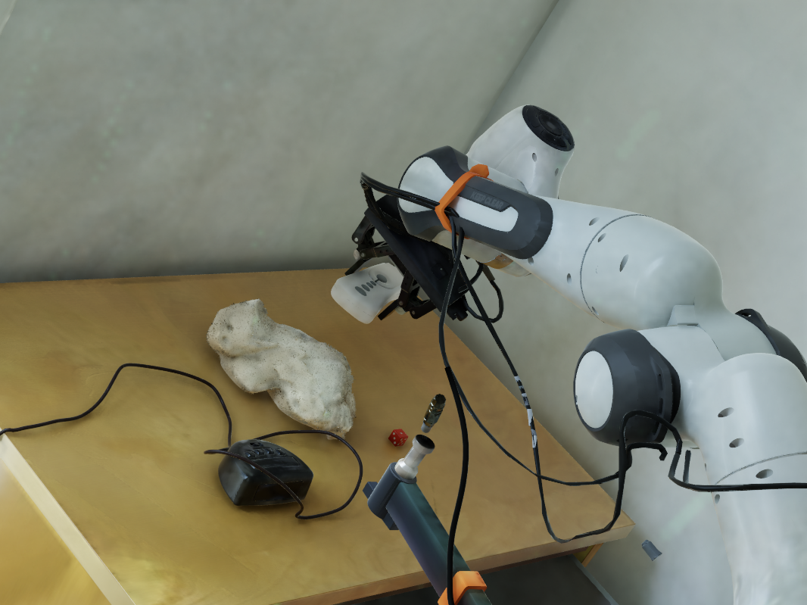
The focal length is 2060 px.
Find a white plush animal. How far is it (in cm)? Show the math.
Location: (244, 335)
Opposite edges: (213, 321), (355, 411)
Apparent size = √((355 − 213)² + (411 − 321)²) = 168 px
Physical size ≈ 18.9 cm
Depth = focal length × physical size ÷ apparent size = 2060 × 18.9 ÷ 168 = 231.8 cm
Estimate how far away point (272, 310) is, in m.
2.465
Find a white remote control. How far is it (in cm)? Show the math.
Location: (357, 300)
Opposite edges: (355, 272), (384, 305)
Apparent size = √((384 − 355)² + (305 − 272)²) = 44 px
Physical size ≈ 5.3 cm
Depth = focal length × physical size ÷ apparent size = 2060 × 5.3 ÷ 44 = 248.1 cm
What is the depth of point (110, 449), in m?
2.072
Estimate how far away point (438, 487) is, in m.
2.323
